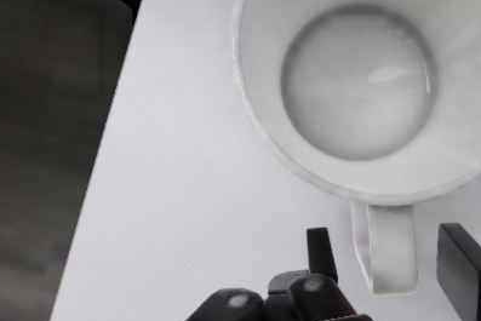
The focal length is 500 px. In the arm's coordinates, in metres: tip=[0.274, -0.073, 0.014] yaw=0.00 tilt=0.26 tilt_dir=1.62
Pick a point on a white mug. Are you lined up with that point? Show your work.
White mug: at (439, 30)
Going straight down, the gripper lands at: (367, 234)
Gap right in the picture ≈ 0.033 m
Gap up in the picture ≈ 0.083 m
Picture right, in the arm's axes = (cos(yaw), sin(yaw)) = (cos(0.00), sin(0.00)) = (1.000, 0.000)
Picture up, in the arm's axes = (-sin(yaw), cos(yaw)) = (0.000, 1.000)
Move = gap right × picture right + gap up × picture up = 0.033 × (1.000, 0.000) + 0.083 × (0.000, 1.000) = (0.033, 0.083) m
Target = tip + move = (0.274, -0.073) + (0.033, 0.083) = (0.307, 0.010) m
Distance to move = √(0.033² + 0.083²) = 0.089 m
Lined up (within 0.02 m)? 0.089 ≥ 0.02, so no
